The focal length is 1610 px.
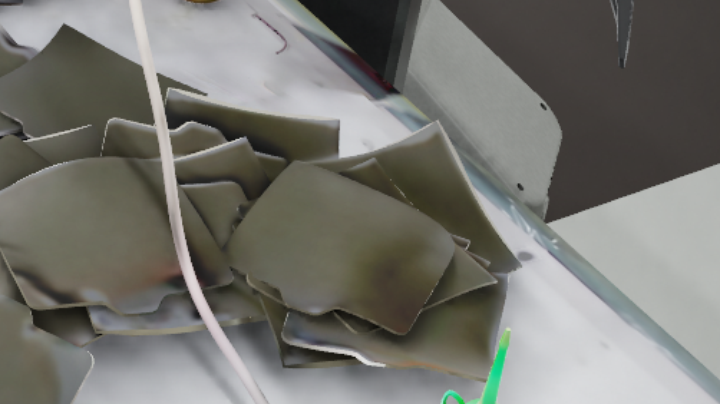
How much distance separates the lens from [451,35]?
6.342ft

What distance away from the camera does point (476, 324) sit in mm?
1021

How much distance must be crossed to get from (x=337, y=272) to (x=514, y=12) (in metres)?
1.970

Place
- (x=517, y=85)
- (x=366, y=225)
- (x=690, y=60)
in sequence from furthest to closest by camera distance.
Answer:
1. (x=690, y=60)
2. (x=517, y=85)
3. (x=366, y=225)

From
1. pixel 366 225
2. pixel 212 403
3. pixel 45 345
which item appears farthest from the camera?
pixel 366 225

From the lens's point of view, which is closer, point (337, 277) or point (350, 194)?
point (337, 277)

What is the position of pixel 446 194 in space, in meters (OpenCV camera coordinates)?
(0.060, -0.006, 1.123)

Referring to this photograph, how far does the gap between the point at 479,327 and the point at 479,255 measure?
0.084 meters

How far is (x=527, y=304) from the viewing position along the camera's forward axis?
1.097m

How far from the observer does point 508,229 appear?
3.805 ft

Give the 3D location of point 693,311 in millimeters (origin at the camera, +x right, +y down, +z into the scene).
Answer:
(283, 93, 1374)

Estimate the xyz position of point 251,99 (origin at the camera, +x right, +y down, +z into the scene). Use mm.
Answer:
(-84, -79, 1239)

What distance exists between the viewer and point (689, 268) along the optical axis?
1420 mm

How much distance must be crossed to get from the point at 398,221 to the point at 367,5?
556 millimetres

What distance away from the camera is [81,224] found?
995mm

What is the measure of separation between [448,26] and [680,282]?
631 millimetres

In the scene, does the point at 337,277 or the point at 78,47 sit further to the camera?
the point at 78,47

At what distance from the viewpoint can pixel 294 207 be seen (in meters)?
1.043

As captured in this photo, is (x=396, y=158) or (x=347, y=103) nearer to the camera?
(x=396, y=158)

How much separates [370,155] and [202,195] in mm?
142

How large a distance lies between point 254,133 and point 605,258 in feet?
1.389

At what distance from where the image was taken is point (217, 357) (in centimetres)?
100.7

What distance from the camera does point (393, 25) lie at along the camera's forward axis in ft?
5.165
